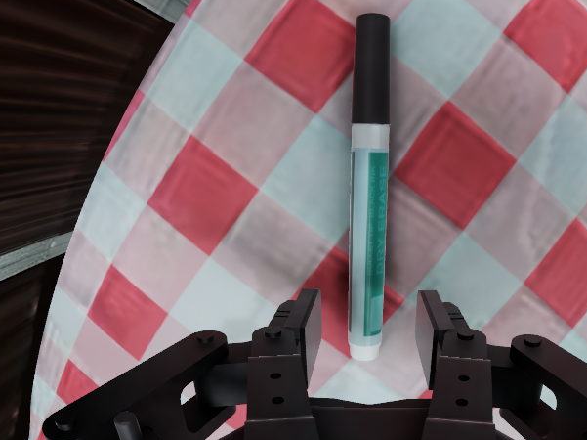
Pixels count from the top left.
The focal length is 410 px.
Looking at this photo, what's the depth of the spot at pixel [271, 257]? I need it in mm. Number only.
186
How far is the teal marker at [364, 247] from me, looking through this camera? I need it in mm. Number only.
161
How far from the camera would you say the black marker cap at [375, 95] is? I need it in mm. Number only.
149
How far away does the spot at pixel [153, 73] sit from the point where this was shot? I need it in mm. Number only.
180
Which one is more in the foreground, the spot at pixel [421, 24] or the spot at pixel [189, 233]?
spot at pixel [421, 24]
